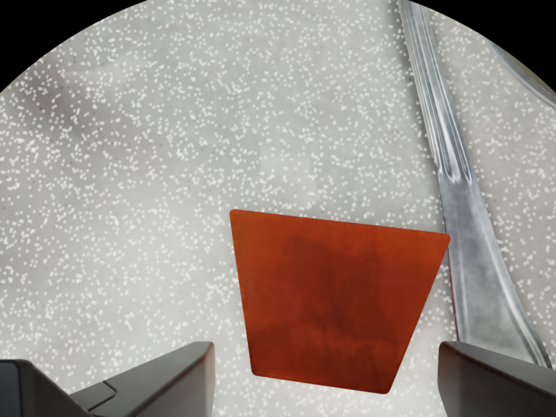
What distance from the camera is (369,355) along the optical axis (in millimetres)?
103

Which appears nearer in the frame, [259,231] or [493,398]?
[493,398]

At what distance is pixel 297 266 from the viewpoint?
0.109 metres

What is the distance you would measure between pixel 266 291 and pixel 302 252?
0.010 meters

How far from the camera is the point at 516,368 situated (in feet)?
0.297

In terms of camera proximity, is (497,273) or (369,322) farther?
(497,273)

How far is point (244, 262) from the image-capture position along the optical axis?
110 mm

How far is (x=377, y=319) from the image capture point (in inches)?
4.12

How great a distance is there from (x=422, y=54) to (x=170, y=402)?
110 mm

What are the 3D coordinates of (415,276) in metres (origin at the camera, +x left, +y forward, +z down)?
(-0.026, 0.106, 0.013)

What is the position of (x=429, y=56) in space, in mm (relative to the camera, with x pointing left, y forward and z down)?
(-40, 148, -40)

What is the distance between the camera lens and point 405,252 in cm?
10.8

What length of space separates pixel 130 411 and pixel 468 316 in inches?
3.76

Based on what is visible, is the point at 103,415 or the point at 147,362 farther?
the point at 147,362

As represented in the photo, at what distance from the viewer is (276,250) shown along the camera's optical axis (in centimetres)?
11.0

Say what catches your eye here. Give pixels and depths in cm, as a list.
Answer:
- silver spoon (493, 313): 13.8 cm
- red block (360, 302): 10.6 cm

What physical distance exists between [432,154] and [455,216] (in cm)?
1.7

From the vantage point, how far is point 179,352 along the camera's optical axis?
0.340ft
